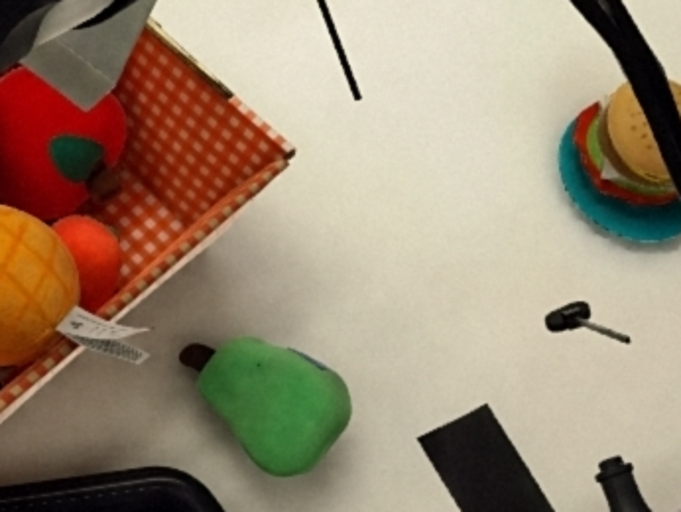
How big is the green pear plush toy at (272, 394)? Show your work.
Physical span ~ 8.1 cm
Endpoints: (222, 344), (328, 450)
Span in pixels = sqrt((328 - 222)**2 + (450 - 344)**2) = 150 px
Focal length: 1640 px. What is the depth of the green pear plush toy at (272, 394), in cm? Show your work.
Depth = focal length * physical span / span in pixels = 1640 * 8.1 / 150 = 88.6 cm
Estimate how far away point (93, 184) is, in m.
0.895
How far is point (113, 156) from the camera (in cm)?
91.4
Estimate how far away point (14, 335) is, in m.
0.780
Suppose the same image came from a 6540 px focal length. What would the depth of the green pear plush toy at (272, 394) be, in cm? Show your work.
Depth = focal length * physical span / span in pixels = 6540 * 8.1 / 150 = 353.2 cm
